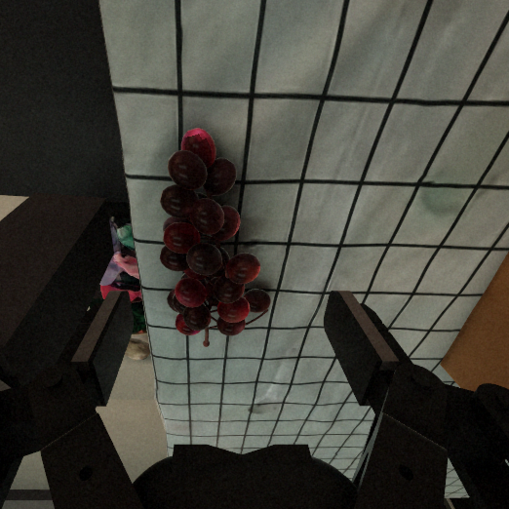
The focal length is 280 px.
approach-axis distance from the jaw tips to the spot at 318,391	4.3 inches
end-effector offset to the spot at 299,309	2.7 inches to the right, 3.4 inches down and 3.6 inches forward
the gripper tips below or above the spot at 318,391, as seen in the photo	above
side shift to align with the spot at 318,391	4.6 inches to the right
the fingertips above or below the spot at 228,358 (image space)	above
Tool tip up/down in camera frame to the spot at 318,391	down
